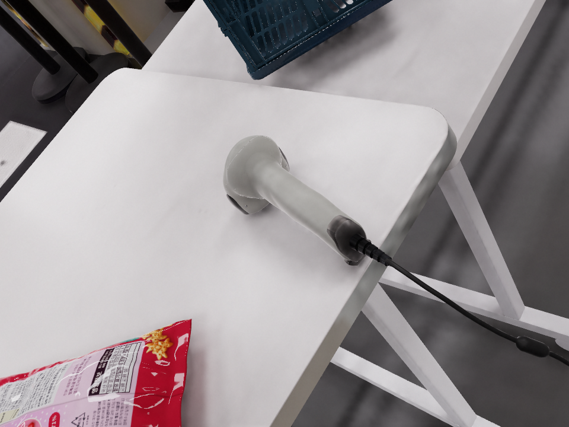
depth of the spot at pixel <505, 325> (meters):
1.230
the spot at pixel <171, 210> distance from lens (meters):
0.681
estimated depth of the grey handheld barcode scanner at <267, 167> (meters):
0.540
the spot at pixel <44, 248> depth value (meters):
0.759
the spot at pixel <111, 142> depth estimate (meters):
0.830
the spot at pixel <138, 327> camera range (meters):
0.598
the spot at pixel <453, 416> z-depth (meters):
1.036
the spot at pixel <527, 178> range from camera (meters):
1.403
